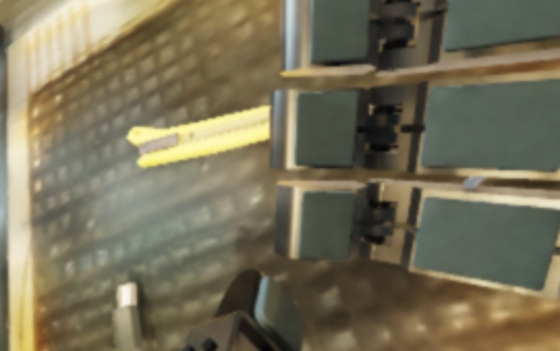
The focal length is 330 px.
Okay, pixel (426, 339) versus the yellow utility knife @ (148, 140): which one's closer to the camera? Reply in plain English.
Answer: The nearer to the camera, of pixel (426, 339) and the yellow utility knife @ (148, 140), is pixel (426, 339).
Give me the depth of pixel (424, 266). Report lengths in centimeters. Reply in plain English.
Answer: From the lens, pixel (424, 266) is about 10.6 cm away.
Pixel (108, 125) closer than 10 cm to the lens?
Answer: No
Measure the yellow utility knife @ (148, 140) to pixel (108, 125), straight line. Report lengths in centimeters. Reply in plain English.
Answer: Between the yellow utility knife @ (148, 140) and pixel (108, 125), the distance is 4.6 cm.
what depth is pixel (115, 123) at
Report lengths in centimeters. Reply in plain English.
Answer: The distance from the camera to pixel (115, 123) is 21.6 cm.
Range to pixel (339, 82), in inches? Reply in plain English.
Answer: Seen from the camera, pixel (339, 82) lies at a depth of 7.2 in.
